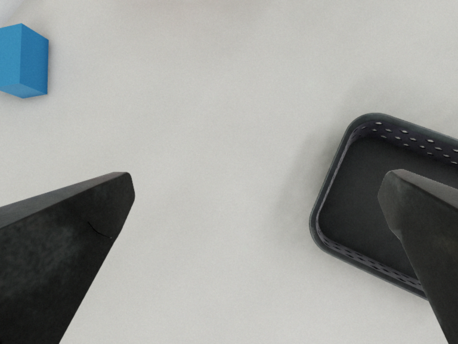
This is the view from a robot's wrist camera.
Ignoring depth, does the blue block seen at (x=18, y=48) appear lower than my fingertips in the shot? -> No.
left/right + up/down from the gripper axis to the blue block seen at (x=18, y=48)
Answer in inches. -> It's 12.3 in to the left and 0.9 in up.
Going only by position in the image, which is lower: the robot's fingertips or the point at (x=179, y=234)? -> The point at (x=179, y=234) is lower in the image.
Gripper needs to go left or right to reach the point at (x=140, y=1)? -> Left, judging by the image.
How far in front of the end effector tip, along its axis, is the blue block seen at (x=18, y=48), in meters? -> 0.320 m in the pointing direction.
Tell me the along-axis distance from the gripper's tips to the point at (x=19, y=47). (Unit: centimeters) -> Looks like 32.1 cm.
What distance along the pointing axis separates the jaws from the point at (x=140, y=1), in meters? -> Roughly 0.378 m ahead of the tips.
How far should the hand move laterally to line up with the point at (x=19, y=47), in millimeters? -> My estimate is 310 mm to the left.
